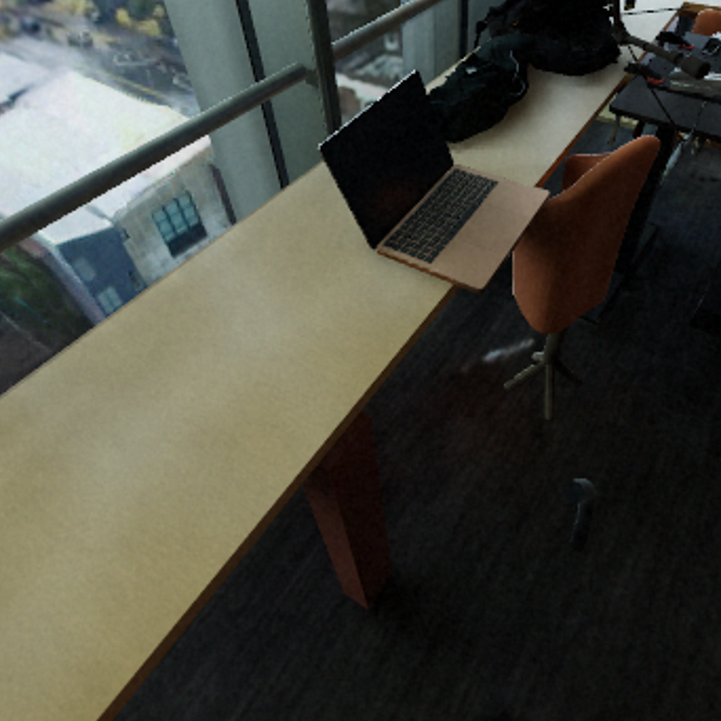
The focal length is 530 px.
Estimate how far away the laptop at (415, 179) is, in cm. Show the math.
Physical span ≈ 37.3 cm
Edge pixels: (351, 120), (505, 262)
Span in the image = √((505 - 351)² + (262 - 120)²) = 209 px
Depth = focal length · physical span / span in the image = 530 · 37.3 / 209 = 94.6 cm
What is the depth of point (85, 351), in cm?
82.9
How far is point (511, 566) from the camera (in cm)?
128.8
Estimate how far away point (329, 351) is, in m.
0.817
